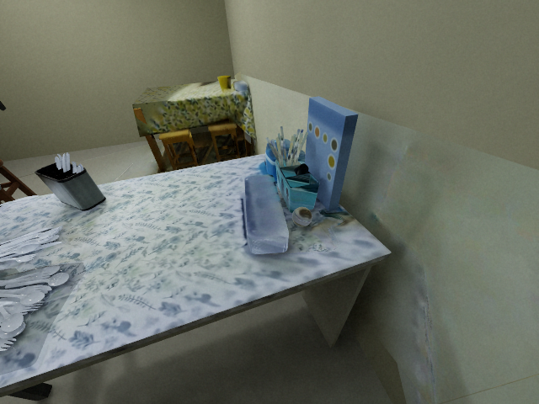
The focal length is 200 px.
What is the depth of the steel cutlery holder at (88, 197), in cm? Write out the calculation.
Actual size ≈ 22.5 cm
Edge pixels: (53, 163), (93, 207)
Apparent size = sqrt((93 - 53)^2 + (207 - 163)^2) = 59 px
Depth = focal length * actual size / apparent size = 200 * 22.5 / 59 = 76.3 cm
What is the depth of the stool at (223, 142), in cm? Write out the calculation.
Actual size ≈ 37.1 cm
Edge pixels: (221, 123), (226, 157)
Apparent size = sqrt((226 - 221)^2 + (157 - 123)^2) = 34 px
Depth = focal length * actual size / apparent size = 200 * 37.1 / 34 = 218.2 cm
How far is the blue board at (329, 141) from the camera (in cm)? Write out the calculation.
Actual size ≈ 31.4 cm
Edge pixels: (323, 206), (334, 102)
Apparent size = sqrt((334 - 323)^2 + (206 - 102)^2) = 105 px
Depth = focal length * actual size / apparent size = 200 * 31.4 / 105 = 59.8 cm
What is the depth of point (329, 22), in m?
0.71
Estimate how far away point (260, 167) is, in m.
0.92
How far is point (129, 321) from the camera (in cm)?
43.7
